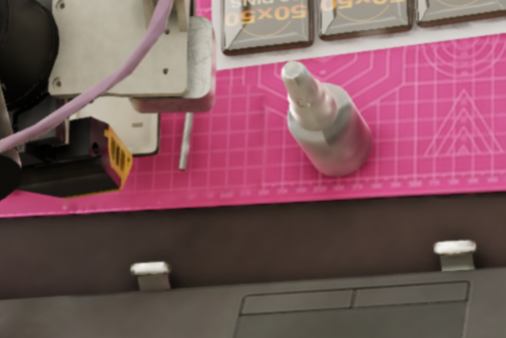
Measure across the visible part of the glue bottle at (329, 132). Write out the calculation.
Real span: about 3.3 cm
Endpoints: (304, 151), (358, 112)
Span in pixels = sqrt((358 - 304)^2 + (151 - 112)^2) = 67 px
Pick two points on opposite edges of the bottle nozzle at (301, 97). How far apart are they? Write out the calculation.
Real span: about 1.9 cm
Endpoints: (289, 105), (323, 85)
Span in pixels = sqrt((323 - 289)^2 + (105 - 85)^2) = 39 px
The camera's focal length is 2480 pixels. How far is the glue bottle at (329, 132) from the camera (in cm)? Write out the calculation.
Distance = focal length * real span / span in pixels = 2480 * 3.3 / 67 = 122.1 cm
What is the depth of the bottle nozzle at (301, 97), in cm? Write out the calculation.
Distance = focal length * real span / span in pixels = 2480 * 1.9 / 39 = 120.8 cm
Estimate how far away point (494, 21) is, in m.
1.278
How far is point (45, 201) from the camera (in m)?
1.330
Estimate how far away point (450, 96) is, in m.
1.275
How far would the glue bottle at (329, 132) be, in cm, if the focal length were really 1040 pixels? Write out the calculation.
Distance = focal length * real span / span in pixels = 1040 * 3.3 / 67 = 51.2 cm
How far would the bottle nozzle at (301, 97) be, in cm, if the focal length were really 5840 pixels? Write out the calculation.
Distance = focal length * real span / span in pixels = 5840 * 1.9 / 39 = 284.5 cm
